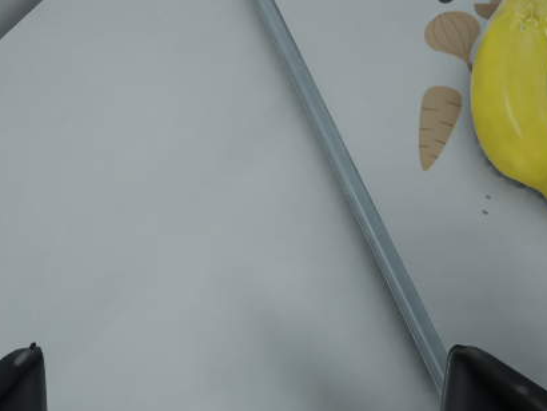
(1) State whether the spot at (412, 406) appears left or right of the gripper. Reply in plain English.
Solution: The answer is right.
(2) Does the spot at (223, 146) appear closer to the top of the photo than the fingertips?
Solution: Yes.
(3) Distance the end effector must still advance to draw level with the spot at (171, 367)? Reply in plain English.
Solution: Roughly 0.16 m.
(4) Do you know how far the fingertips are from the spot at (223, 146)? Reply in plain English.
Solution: Approximately 0.22 m.
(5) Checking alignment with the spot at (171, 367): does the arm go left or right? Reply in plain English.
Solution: Confirmed: left.
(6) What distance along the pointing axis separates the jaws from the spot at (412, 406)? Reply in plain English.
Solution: Around 0.13 m to go.
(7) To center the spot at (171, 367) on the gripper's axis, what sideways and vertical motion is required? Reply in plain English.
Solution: Move the gripper 0.03 m to the left and 0.10 m down.
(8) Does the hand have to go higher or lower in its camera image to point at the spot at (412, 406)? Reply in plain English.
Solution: The answer is down.
